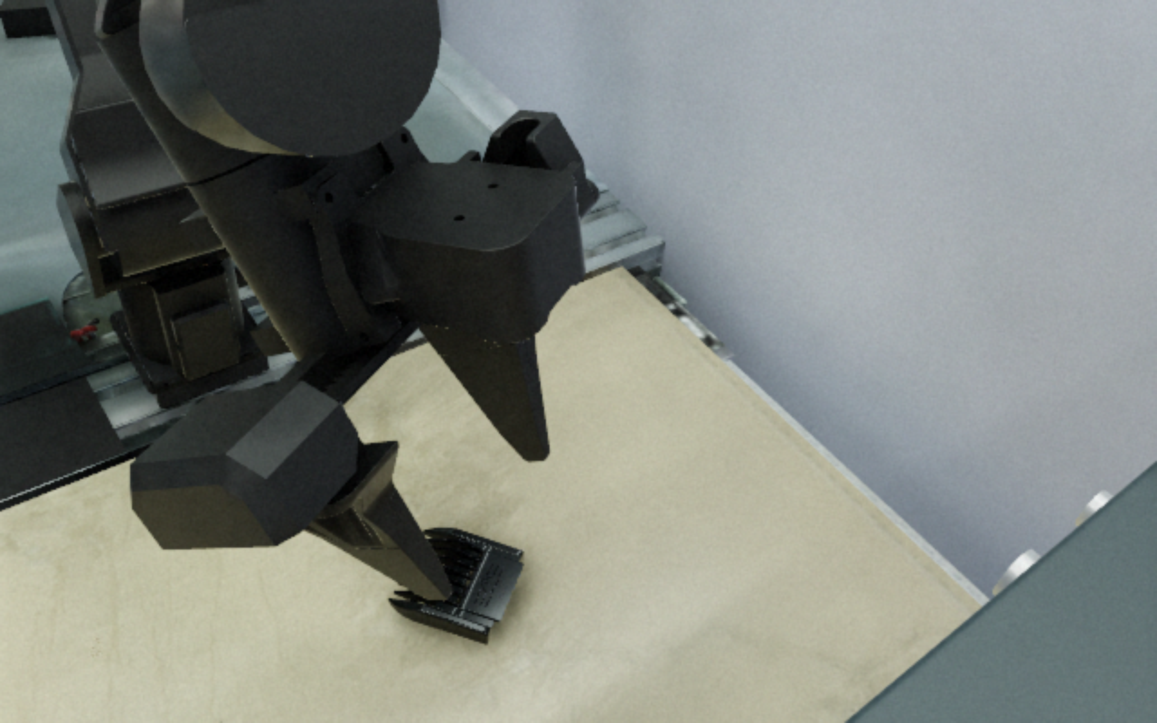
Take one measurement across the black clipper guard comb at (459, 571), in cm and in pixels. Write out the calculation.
True size ≈ 4.9 cm
Edges: (440, 630), (472, 533)
Apparent size = √((472 − 440)² + (630 − 533)²) = 102 px
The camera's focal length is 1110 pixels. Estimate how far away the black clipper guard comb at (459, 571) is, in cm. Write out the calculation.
Distance = focal length × true size / apparent size = 1110 × 4.9 / 102 = 53.3 cm
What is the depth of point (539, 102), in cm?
77.0
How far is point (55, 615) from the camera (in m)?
0.482
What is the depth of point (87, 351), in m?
0.595
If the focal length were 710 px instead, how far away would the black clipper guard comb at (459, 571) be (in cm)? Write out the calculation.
Distance = focal length × true size / apparent size = 710 × 4.9 / 102 = 34.1 cm
